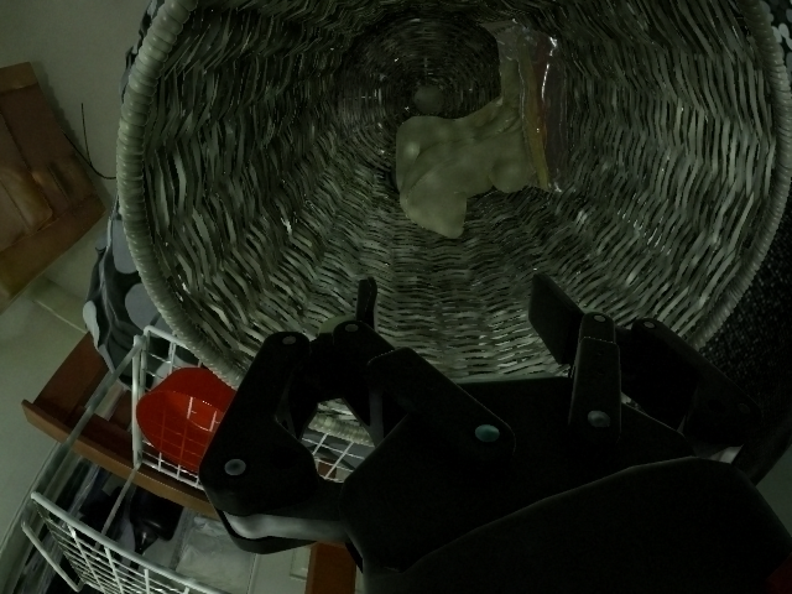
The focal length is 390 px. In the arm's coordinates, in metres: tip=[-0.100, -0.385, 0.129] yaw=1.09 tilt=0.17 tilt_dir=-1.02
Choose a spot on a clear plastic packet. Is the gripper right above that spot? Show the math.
Clear plastic packet: at (545, 141)
Going straight down, the gripper lands at: (434, 187)
Error right in the picture ≈ 0.081 m
Error up in the picture ≈ 0.041 m
Picture right, in the arm's axes = (cos(yaw), sin(yaw)) = (cos(1.09), sin(1.09)) = (0.462, 0.887)
Picture up, in the arm's axes = (-sin(yaw), cos(yaw)) = (-0.887, 0.462)
Move = error right × picture right + error up × picture up = 0.081 × (0.462, 0.887) + 0.041 × (-0.887, 0.462) = (0.001, 0.091) m
Goal = tip + move = (-0.100, -0.385) + (0.001, 0.091) = (-0.099, -0.294) m
Length of the move = √(0.001² + 0.091²) = 0.091 m
Lined up (within 0.02 m)? 0.091 ≥ 0.02, so no
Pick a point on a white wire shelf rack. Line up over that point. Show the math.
White wire shelf rack: at (172, 337)
Going straight down, the gripper lands at: (434, 187)
Error right in the picture ≈ -0.221 m
Error up in the picture ≈ -0.110 m
Picture right, in the arm's axes = (cos(yaw), sin(yaw)) = (cos(1.09), sin(1.09)) = (0.462, 0.887)
Picture up, in the arm's axes = (-sin(yaw), cos(yaw)) = (-0.887, 0.462)
Move = error right × picture right + error up × picture up = -0.221 × (0.462, 0.887) + (-0.110) × (-0.887, 0.462) = (-0.005, -0.247) m
Goal = tip + move = (-0.100, -0.385) + (-0.005, -0.247) = (-0.105, -0.632) m
Length of the move = √((-0.005)² + (-0.247)²) = 0.247 m
Lined up before moving (within 0.02 m)? 0.247 ≥ 0.02, so no
